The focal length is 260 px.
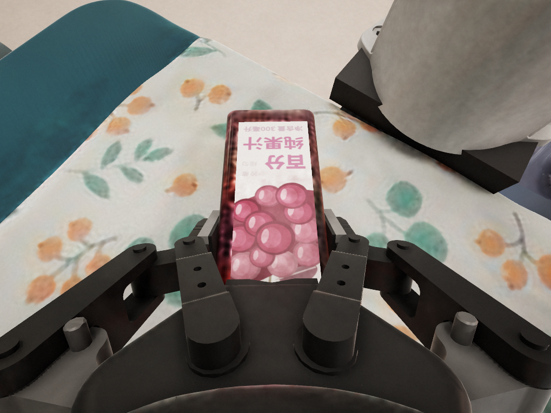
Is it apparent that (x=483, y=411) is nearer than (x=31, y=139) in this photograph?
Yes

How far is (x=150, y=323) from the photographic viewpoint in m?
0.190

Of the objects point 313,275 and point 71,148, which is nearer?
point 313,275

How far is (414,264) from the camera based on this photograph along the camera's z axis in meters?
0.094

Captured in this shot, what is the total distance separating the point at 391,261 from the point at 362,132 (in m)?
0.171

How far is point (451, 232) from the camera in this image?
21.5cm

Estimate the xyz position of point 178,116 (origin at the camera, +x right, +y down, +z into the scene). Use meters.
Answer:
(-0.093, -0.086, 0.249)

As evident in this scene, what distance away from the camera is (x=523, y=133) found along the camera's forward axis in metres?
0.206

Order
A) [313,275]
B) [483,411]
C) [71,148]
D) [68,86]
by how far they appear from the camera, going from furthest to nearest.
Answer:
1. [68,86]
2. [71,148]
3. [313,275]
4. [483,411]

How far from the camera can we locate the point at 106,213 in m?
0.217

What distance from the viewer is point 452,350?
0.069m

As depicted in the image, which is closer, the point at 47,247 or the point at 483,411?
the point at 483,411

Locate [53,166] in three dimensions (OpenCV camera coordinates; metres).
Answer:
(-0.196, -0.036, 0.231)

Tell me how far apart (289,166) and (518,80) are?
0.500ft

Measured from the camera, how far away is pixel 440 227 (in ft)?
0.709

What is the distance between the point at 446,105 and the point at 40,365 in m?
0.247

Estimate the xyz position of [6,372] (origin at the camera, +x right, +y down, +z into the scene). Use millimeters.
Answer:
(-59, 36, 57)

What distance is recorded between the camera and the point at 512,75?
0.520 ft

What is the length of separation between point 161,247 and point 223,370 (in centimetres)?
17.1

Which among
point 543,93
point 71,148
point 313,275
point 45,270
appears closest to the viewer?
point 313,275

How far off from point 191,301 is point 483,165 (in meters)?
0.246

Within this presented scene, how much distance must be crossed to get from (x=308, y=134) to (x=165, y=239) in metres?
0.140

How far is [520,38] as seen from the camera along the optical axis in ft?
0.466
